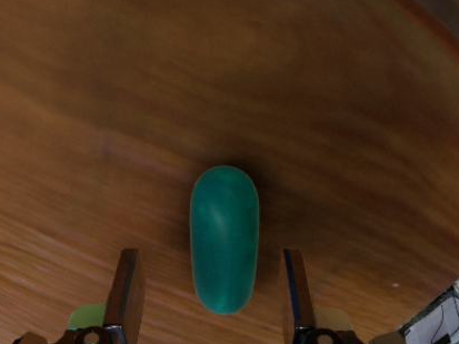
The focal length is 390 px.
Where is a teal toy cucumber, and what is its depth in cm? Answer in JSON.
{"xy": [227, 209], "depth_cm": 12.6}
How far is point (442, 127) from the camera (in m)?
0.124
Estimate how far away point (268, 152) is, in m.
0.134
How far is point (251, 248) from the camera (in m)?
0.138
